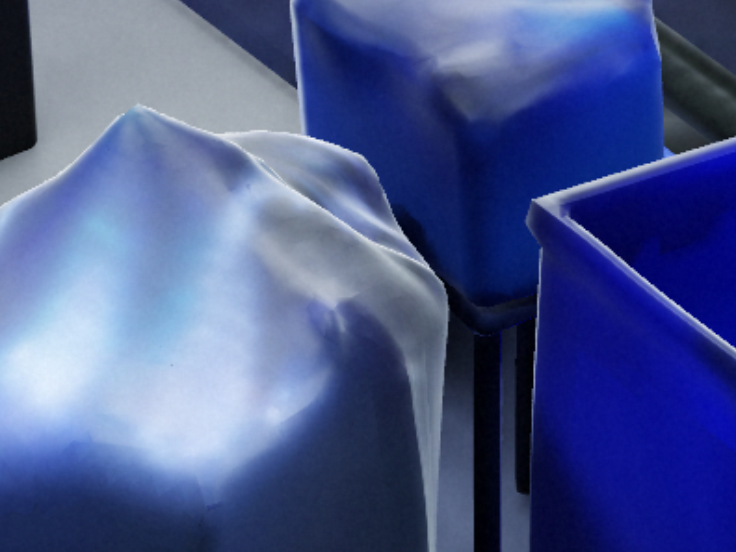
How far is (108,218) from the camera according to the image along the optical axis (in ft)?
11.254

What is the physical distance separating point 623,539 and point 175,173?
437 mm

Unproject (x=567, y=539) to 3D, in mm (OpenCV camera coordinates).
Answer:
(153, 202, 3610)

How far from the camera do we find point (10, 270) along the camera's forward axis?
11.289 ft

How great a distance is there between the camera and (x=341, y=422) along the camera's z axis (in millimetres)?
3336

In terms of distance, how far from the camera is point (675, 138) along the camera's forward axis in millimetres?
4616

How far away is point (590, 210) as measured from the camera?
138.52 inches

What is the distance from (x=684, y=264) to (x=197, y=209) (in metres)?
0.411

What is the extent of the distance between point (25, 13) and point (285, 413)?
0.982m

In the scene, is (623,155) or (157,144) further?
(623,155)

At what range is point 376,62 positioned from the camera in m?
3.720

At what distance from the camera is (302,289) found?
336.1cm

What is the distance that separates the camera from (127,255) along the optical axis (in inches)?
134.24

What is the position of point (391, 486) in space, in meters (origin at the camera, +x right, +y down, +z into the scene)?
(0.017, 0.152, 3.409)

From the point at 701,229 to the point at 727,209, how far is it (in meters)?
0.026
